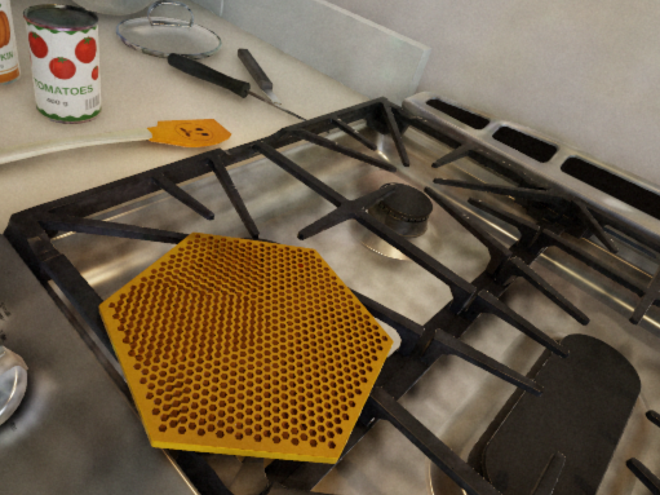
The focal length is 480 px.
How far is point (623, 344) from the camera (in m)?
0.50
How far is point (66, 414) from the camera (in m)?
0.28
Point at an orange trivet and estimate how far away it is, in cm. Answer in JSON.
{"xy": [264, 356], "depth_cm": 30.5}
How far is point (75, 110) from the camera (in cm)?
56.1
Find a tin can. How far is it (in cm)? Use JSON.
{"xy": [72, 100], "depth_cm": 55.2}
